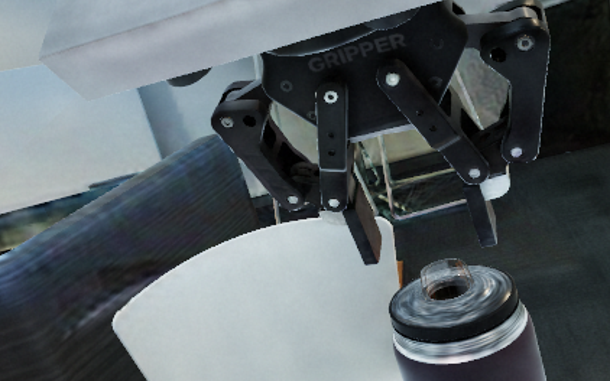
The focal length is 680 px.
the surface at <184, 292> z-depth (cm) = 110.1
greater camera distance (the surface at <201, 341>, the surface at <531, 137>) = surface at <201, 341>
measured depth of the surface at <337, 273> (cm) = 112.6
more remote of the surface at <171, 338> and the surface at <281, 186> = surface at <171, 338>
